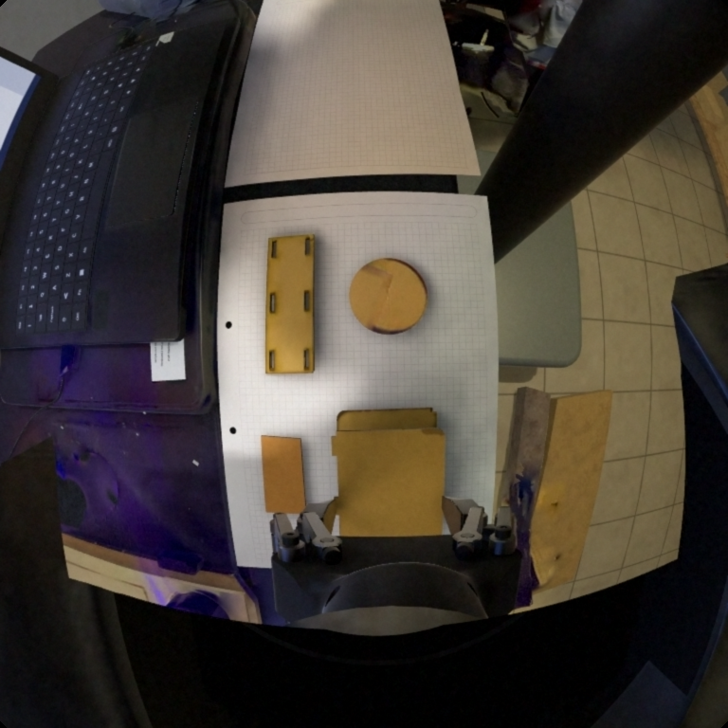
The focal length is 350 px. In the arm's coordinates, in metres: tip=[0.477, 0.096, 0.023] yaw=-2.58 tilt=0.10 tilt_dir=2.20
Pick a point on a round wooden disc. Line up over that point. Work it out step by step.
Round wooden disc: at (391, 299)
Spot straight below the gripper: (387, 490)
Gap right in the picture ≈ 0.006 m
Gap up in the picture ≈ 0.138 m
Picture right, in the arm's axes = (cos(yaw), sin(yaw)) = (cos(-2.58), sin(-2.58)) = (-0.846, -0.533)
Picture up, in the arm's axes = (-sin(yaw), cos(yaw)) = (0.533, -0.846)
Move = gap right * picture right + gap up * picture up = 0.006 * (-0.846, -0.533) + 0.138 * (0.533, -0.846) = (0.068, -0.120) m
Target = tip + move = (0.477, 0.096) + (0.068, -0.120) = (0.545, -0.024) m
Distance to move = sqrt(0.068^2 + (-0.120)^2) = 0.138 m
Lined up before moving (within 0.02 m)? 0.138 >= 0.02, so no
